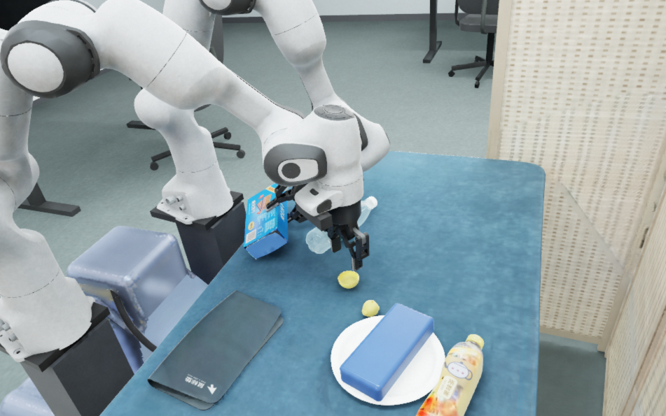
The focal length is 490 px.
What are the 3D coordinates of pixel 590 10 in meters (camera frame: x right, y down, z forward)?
(0.638, -0.490, 1.226)

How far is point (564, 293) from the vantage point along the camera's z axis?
170.6cm

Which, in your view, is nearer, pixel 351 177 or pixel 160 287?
pixel 351 177

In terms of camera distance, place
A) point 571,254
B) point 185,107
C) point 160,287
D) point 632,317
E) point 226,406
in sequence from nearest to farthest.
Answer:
point 185,107, point 226,406, point 160,287, point 632,317, point 571,254

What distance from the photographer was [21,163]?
0.84 metres

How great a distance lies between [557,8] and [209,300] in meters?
1.11

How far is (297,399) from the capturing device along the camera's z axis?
0.85 m

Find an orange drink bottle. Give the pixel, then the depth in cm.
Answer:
[465,363], 81.0 cm

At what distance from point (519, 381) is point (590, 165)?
841 millimetres

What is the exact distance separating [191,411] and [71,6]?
2.222 ft

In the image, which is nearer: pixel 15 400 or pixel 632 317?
pixel 15 400

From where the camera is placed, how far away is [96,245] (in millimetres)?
1256

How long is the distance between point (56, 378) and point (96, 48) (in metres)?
0.68

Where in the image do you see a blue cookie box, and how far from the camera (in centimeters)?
(263, 242), 115.6 centimeters

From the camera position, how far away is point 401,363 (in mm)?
836

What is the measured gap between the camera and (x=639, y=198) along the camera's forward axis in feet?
4.69

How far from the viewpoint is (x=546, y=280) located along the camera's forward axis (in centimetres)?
170.3

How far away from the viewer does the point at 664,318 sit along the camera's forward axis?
1.04 m

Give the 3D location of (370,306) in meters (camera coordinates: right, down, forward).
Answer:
(0.074, 0.198, 0.987)
